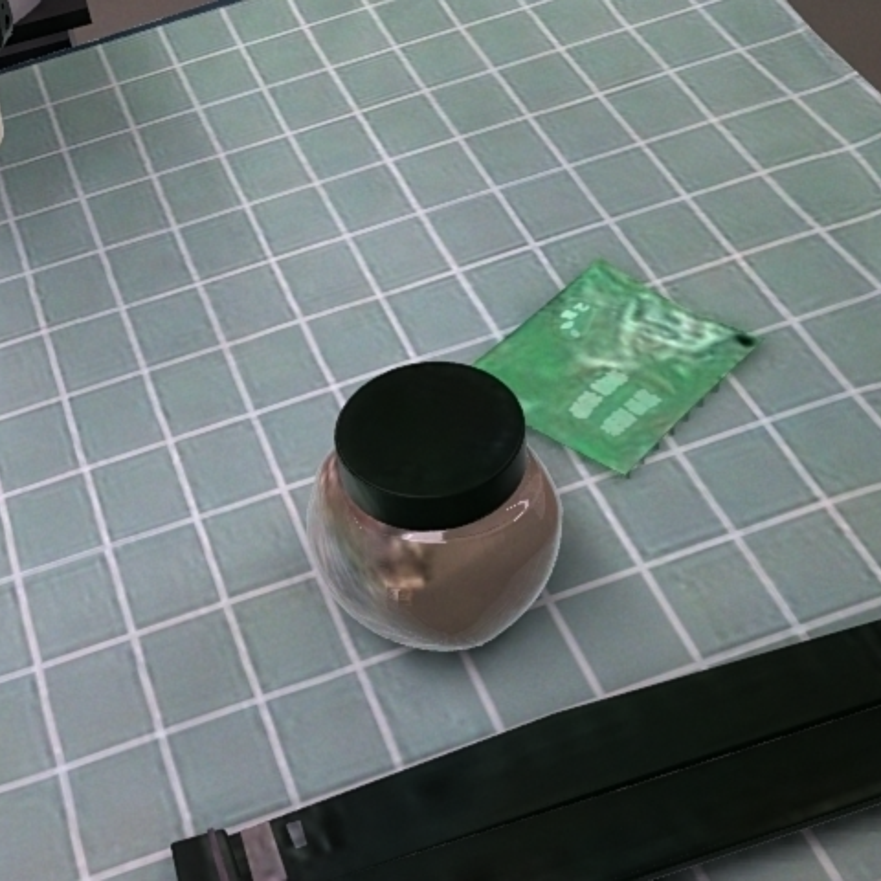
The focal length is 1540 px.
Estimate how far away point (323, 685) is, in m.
0.564
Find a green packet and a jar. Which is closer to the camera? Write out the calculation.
Green packet: pixel (575, 377), depth ≈ 64.0 cm
Jar: pixel (399, 593), depth ≈ 52.1 cm
Comparison: 52.1 < 64.0
Answer: jar
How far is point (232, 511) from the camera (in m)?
0.630
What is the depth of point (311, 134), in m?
0.800
